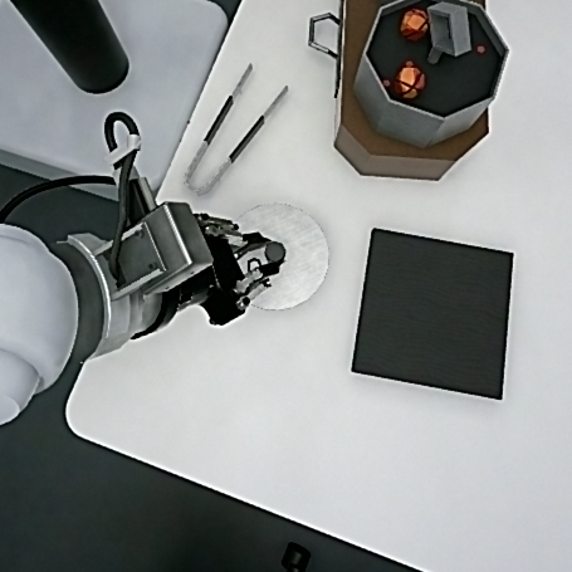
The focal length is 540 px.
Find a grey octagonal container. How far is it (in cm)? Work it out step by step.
Location: (474, 72)
Endpoints: (365, 47), (497, 91)
Apparent size = sqrt((497 - 365)**2 + (91 - 47)**2) = 139 px
Physical size ~ 13.3 cm
Depth = focal length * physical size / apparent size = 540 * 13.3 / 139 = 51.7 cm
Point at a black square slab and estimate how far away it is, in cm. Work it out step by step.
Location: (433, 284)
Endpoints: (360, 300), (507, 326)
Apparent size = sqrt((507 - 360)**2 + (326 - 300)**2) = 149 px
Physical size ~ 16.1 cm
Depth = focal length * physical size / apparent size = 540 * 16.1 / 149 = 58.3 cm
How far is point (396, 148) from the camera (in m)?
0.57
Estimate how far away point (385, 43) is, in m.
0.53
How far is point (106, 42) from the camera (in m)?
1.04
